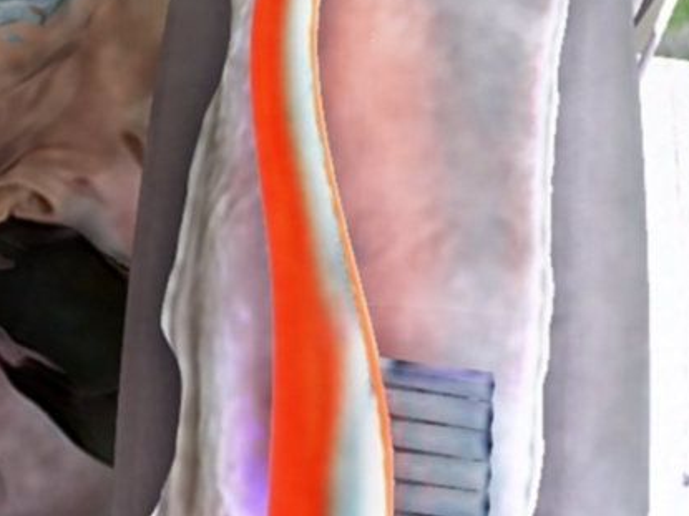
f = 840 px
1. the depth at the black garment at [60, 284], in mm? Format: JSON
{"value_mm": 299}
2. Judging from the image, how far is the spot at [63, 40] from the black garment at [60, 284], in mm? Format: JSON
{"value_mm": 104}
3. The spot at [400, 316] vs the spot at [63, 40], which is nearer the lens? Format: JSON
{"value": "spot at [400, 316]"}
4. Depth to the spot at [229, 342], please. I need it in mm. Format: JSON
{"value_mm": 189}
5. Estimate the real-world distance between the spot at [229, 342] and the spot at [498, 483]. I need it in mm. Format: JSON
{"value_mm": 70}
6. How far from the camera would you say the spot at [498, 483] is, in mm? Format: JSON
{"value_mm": 187}
